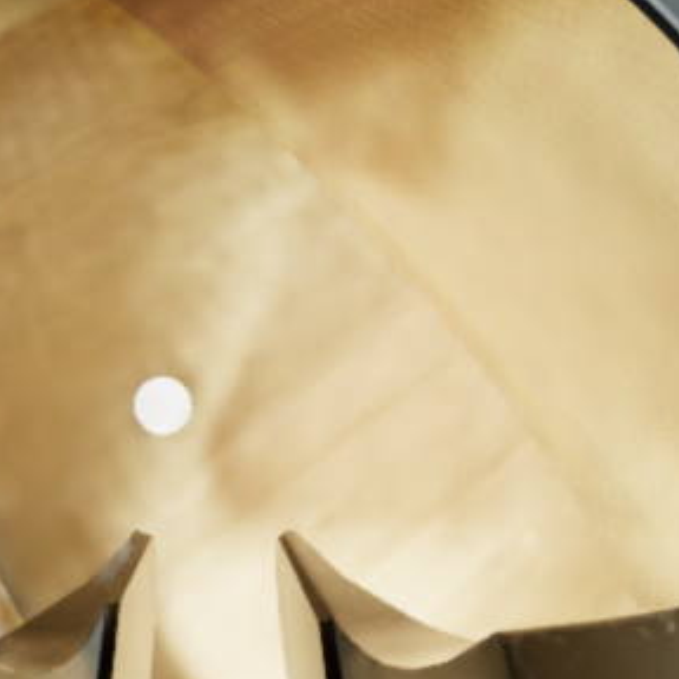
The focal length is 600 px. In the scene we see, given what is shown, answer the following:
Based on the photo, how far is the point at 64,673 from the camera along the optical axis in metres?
0.058

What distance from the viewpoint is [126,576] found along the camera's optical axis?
99 mm

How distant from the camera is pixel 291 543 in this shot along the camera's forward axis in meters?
0.129

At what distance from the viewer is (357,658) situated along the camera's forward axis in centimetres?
7.2

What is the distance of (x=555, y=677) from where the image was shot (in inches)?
1.36

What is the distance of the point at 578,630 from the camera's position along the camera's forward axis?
38 mm

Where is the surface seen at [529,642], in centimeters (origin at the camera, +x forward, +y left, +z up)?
(3.6, -1.4, -2.0)

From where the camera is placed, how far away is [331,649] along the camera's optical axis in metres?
0.083

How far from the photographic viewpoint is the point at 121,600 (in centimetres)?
8.5

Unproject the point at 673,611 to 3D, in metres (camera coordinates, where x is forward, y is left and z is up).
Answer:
(0.040, -0.028, -0.019)

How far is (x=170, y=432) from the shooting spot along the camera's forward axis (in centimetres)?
17.6
